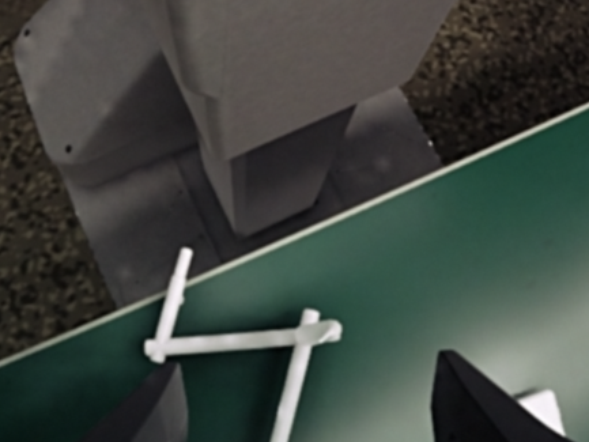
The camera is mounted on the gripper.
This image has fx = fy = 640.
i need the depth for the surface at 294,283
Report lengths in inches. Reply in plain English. Along the camera's viewing axis, the surface at 294,283 is 7.2 inches out.
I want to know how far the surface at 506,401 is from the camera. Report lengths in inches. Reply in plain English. From where the picture was taken, the surface at 506,401 is about 3.2 inches away.
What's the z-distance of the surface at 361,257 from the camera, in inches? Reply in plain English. From the viewpoint of this photo, the surface at 361,257 is 7.3 inches away.
